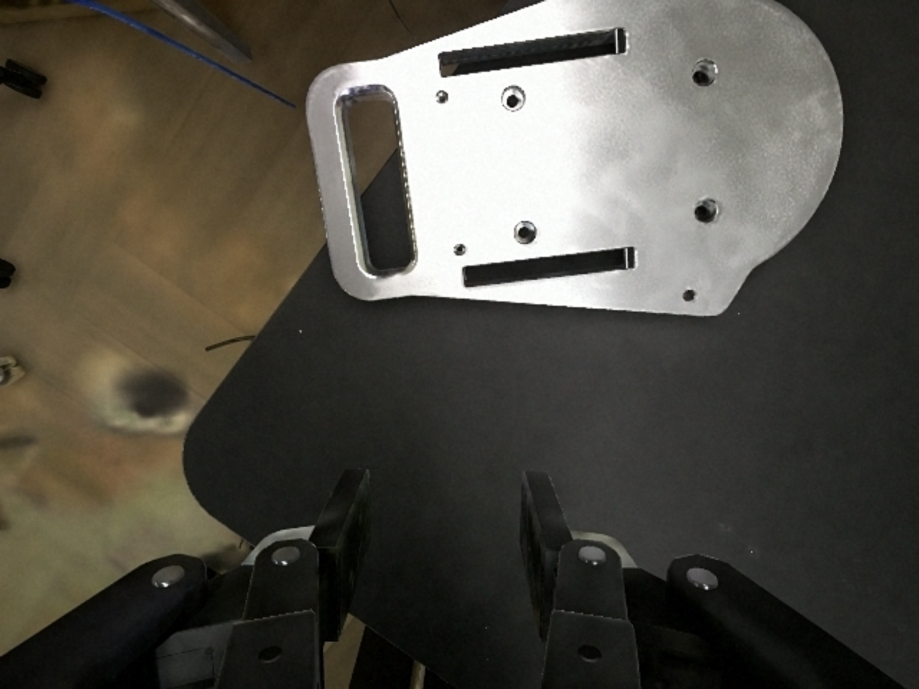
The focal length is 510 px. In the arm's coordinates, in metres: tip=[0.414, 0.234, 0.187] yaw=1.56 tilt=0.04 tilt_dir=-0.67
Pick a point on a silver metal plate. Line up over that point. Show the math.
Silver metal plate: pixel (760, 165)
Going straight down, the gripper lands at: (460, 349)
Error right in the picture ≈ 0.163 m
Error up in the picture ≈ 0.107 m
Picture right, in the arm's axes = (cos(yaw), sin(yaw)) = (cos(1.56), sin(1.56)) = (0.011, 1.000)
Picture up, in the arm's axes = (-sin(yaw), cos(yaw)) = (-1.000, 0.011)
Move = error right × picture right + error up × picture up = 0.163 × (0.011, 1.000) + 0.107 × (-1.000, 0.011) = (-0.105, 0.164) m
New position = tip + move = (0.414, 0.234) + (-0.105, 0.164) = (0.309, 0.398) m
Distance to move = √((-0.105)² + 0.164²) = 0.195 m
Lined up before the move (within 0.02 m)? 0.195 ≥ 0.02, so no
